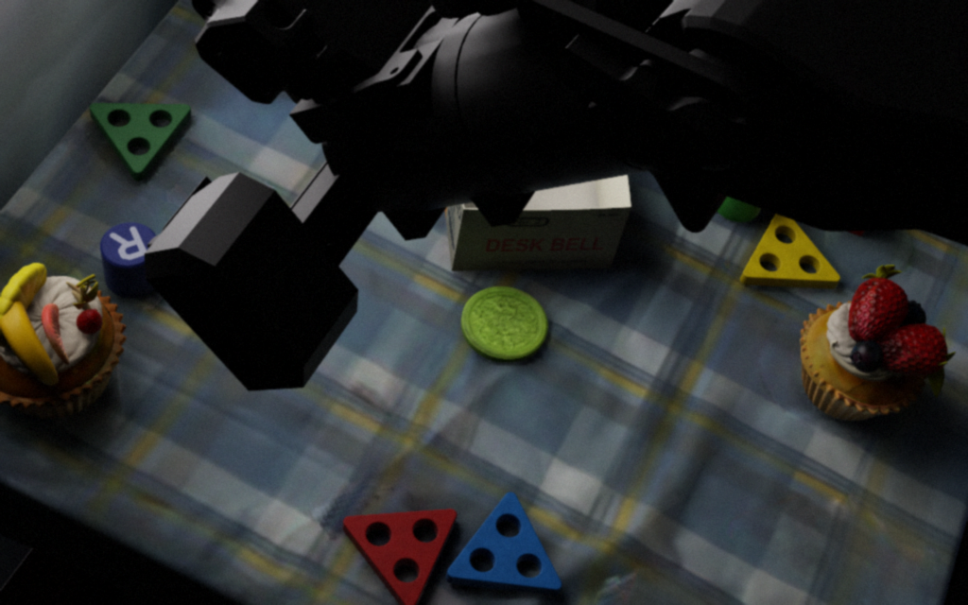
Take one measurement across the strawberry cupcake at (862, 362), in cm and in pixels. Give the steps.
Physical size ≈ 7.3 cm
Endpoints: (810, 400), (926, 318)
Size in the image = √((926 - 810)² + (400 - 318)²) = 142 px
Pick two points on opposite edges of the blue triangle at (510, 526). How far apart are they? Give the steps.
Physical size ≈ 4.8 cm
Endpoints: (503, 589), (514, 493)
Size in the image = √((514 - 503)² + (589 - 493)²) = 97 px
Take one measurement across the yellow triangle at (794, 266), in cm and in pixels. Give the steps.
Physical size ≈ 4.7 cm
Endpoints: (757, 245), (833, 288)
Size in the image = √((833 - 757)² + (288 - 245)²) = 87 px
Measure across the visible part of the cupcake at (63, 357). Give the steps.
Physical size ≈ 6.9 cm
Endpoints: (63, 276), (63, 417)
Size in the image = 417 - 276 = 141 px
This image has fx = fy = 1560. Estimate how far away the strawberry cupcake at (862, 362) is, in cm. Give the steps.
Distance = focal length × physical size / size in the image = 1560 × 7.3 / 142 = 80.2 cm
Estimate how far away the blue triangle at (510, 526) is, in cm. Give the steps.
Distance = focal length × physical size / size in the image = 1560 × 4.8 / 97 = 77.2 cm
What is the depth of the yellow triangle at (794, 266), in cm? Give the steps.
Distance = focal length × physical size / size in the image = 1560 × 4.7 / 87 = 84.3 cm
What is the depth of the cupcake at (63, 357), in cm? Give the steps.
Distance = focal length × physical size / size in the image = 1560 × 6.9 / 141 = 76.3 cm
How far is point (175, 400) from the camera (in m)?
0.76
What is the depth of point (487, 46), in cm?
44.7
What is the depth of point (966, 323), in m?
0.85
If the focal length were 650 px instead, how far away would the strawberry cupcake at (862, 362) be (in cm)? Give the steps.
Distance = focal length × physical size / size in the image = 650 × 7.3 / 142 = 33.4 cm
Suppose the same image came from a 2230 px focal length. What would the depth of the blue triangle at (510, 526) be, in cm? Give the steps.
Distance = focal length × physical size / size in the image = 2230 × 4.8 / 97 = 110.4 cm
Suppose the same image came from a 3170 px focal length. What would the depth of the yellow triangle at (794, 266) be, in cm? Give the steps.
Distance = focal length × physical size / size in the image = 3170 × 4.7 / 87 = 171.3 cm
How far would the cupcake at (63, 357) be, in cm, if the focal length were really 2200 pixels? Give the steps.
Distance = focal length × physical size / size in the image = 2200 × 6.9 / 141 = 107.7 cm
